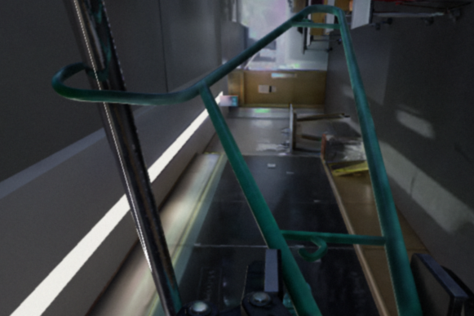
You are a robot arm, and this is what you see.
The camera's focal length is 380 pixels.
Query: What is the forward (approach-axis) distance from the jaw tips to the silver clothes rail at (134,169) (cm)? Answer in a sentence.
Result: The axial distance from the jaws to the silver clothes rail at (134,169) is 17.6cm.
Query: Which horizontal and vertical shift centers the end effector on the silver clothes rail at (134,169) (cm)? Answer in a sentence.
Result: Getting the TCP in line with the silver clothes rail at (134,169) takes 15.2cm to the left and 0.5cm up.
